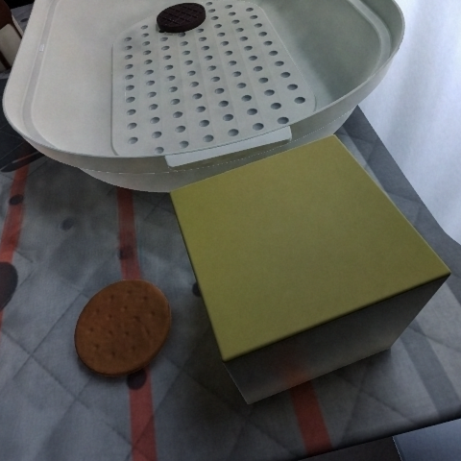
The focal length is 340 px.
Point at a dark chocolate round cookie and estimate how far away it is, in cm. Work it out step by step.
Pixel: (169, 22)
Edge pixels: (157, 22), (205, 13)
Span in the image = √((205 - 157)² + (22 - 13)²) = 49 px
Actual span ≈ 4.3 cm
Depth = focal length × actual span / span in the image = 340 × 4.3 / 49 = 29.8 cm
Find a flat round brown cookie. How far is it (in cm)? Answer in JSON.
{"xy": [124, 327], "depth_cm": 15.0}
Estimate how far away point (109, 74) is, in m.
0.283
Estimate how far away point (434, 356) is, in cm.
13.1
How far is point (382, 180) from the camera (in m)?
0.183
